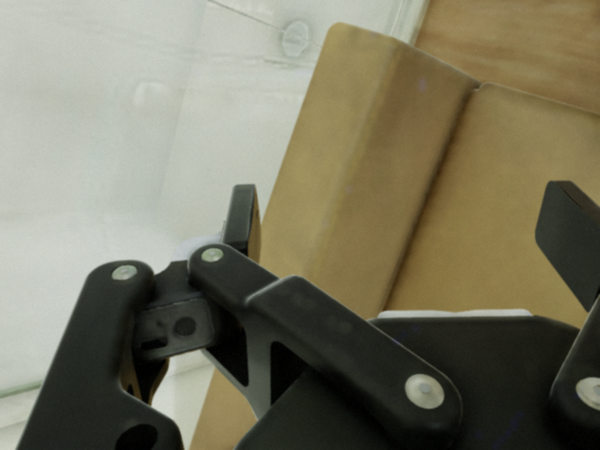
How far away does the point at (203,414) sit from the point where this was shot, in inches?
about 31.1 inches
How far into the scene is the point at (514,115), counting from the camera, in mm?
about 721 millimetres
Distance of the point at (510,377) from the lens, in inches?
about 3.4 inches
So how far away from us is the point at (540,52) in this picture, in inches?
about 45.3 inches
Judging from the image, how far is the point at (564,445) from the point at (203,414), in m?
about 0.783 metres
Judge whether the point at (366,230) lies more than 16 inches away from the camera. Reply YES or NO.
YES
